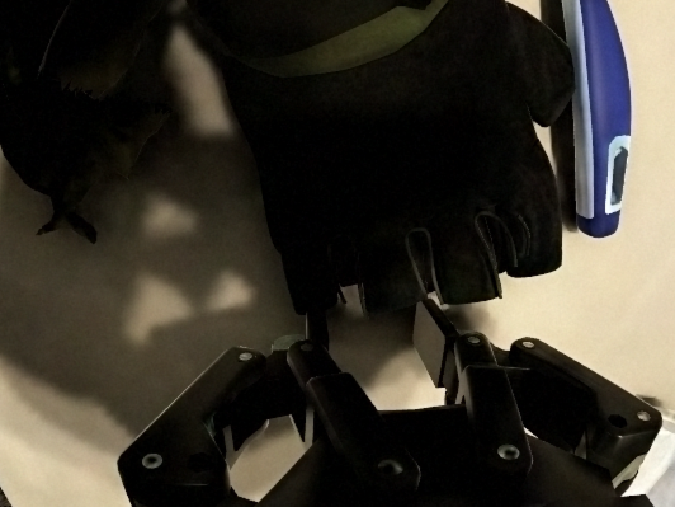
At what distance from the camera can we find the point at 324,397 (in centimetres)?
9.0

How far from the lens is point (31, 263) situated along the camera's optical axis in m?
0.149

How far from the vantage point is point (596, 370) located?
0.196 m

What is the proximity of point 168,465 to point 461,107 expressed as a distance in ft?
0.439

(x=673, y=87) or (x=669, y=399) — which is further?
(x=669, y=399)

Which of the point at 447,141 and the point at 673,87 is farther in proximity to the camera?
the point at 673,87

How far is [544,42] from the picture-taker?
12.6 cm

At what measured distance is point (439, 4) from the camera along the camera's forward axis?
0.104 m

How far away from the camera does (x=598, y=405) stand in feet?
0.289

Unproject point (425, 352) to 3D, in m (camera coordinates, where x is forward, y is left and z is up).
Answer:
(0.154, -0.035, -0.039)

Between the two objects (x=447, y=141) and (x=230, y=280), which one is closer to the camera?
(x=447, y=141)

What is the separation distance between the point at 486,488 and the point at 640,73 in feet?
0.644

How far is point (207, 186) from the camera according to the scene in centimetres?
14.8

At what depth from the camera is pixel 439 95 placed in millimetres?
125

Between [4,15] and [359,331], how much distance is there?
7.56 inches

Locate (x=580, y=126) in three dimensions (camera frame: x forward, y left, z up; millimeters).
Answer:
(133, -96, 48)

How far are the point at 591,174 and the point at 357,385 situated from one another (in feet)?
0.401
